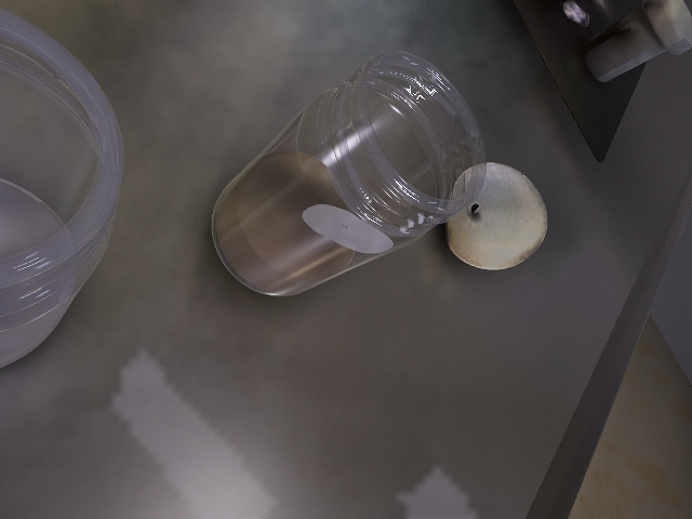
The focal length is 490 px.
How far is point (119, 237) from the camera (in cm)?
16.3
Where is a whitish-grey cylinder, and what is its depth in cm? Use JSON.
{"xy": [619, 41], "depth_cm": 41.1}
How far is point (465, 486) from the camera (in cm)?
22.1
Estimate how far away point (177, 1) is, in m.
0.20
